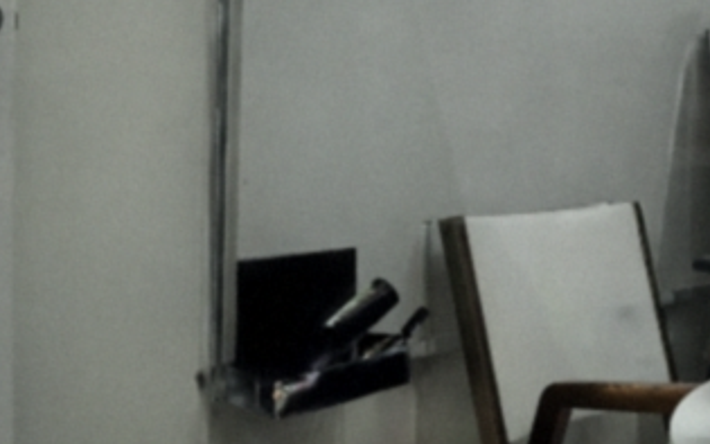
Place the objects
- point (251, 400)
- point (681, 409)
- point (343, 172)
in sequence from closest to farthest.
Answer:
point (681, 409), point (251, 400), point (343, 172)

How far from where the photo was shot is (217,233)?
5.009 feet

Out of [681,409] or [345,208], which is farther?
[345,208]

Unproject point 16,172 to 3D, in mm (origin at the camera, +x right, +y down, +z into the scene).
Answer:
(-338, -50, 1328)

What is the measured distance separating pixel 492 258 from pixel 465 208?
85 millimetres

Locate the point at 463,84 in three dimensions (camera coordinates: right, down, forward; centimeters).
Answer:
(15.0, -19.0, 185.1)

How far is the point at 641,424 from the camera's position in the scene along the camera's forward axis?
234.3 centimetres

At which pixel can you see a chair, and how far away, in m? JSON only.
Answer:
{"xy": [535, 357], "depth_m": 1.867}

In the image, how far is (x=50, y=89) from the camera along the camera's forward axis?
134.9 centimetres

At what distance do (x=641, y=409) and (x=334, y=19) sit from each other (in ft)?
1.934

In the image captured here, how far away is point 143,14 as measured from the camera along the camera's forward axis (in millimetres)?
1430

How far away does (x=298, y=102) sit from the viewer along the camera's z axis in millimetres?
1607

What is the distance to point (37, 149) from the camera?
134.4cm

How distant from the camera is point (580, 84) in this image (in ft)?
6.814

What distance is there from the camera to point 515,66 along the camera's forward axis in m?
1.941

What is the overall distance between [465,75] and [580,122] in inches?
12.19

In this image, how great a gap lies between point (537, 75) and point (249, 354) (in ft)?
2.263

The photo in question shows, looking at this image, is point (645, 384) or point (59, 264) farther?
point (645, 384)
